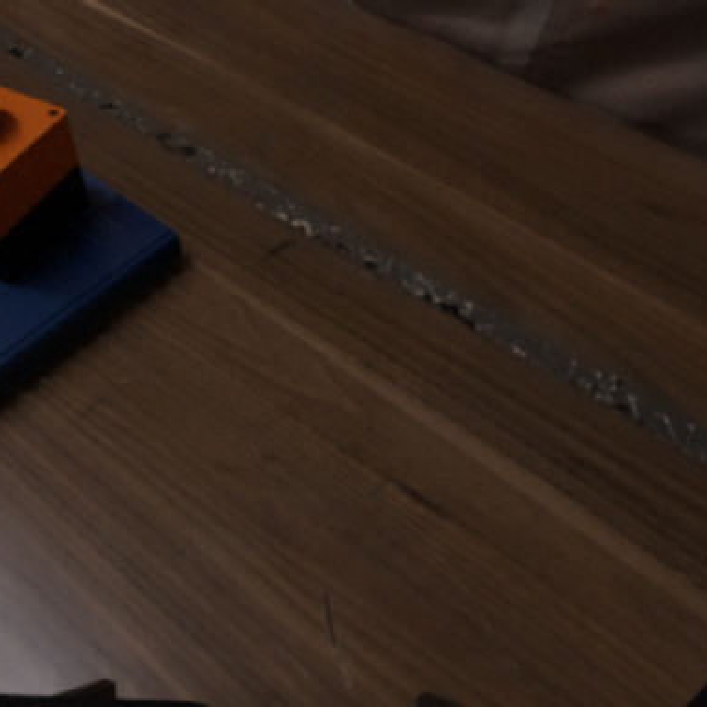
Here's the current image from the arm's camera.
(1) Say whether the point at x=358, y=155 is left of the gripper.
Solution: no
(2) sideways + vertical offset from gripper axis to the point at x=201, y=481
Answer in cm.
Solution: left: 3.6 centimeters, then down: 3.3 centimeters
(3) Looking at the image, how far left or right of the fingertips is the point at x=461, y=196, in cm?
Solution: right: 12.9 centimeters
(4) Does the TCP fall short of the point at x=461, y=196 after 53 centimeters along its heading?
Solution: no
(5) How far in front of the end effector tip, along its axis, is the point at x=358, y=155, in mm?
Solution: 366 millimeters
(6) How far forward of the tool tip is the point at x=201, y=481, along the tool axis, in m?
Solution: 0.150 meters
